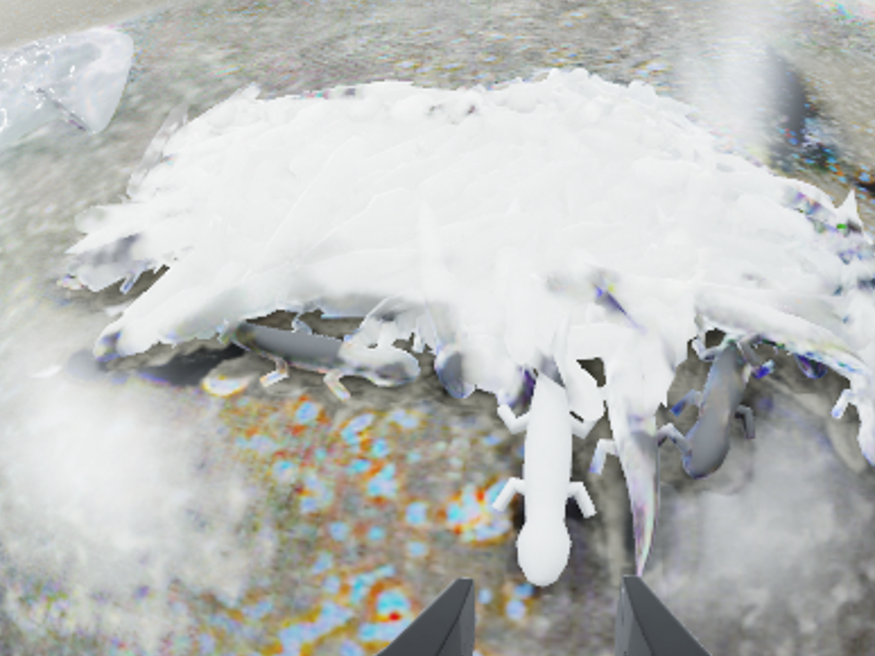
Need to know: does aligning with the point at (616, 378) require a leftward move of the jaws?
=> no
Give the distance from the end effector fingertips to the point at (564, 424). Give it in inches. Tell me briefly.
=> The point at (564, 424) is located 2.9in from the end effector's fingertips.
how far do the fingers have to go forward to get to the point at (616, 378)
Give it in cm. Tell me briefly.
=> To be level with the point at (616, 378), the gripper must still advance 9.0cm.
